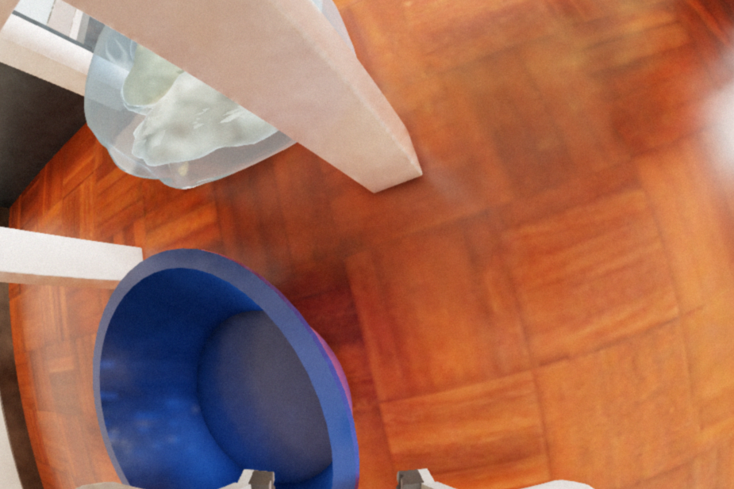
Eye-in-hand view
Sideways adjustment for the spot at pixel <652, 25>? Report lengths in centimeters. 28.5 centimeters right
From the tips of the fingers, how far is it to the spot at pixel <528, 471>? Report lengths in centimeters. 17.7 centimeters
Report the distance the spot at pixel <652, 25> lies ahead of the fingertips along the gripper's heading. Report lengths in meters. 0.018 meters
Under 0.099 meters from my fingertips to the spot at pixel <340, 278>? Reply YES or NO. NO
